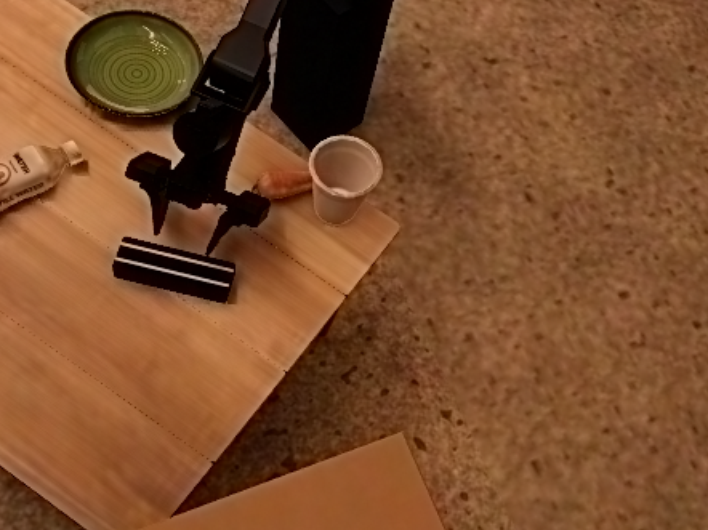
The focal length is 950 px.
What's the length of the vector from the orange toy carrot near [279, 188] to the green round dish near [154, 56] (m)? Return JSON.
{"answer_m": 0.31}

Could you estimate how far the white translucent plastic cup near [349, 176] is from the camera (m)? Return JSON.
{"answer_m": 1.44}

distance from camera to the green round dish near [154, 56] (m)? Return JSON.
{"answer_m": 1.53}

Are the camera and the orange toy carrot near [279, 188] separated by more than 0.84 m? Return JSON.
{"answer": true}

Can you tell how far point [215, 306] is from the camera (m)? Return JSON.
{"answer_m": 1.36}

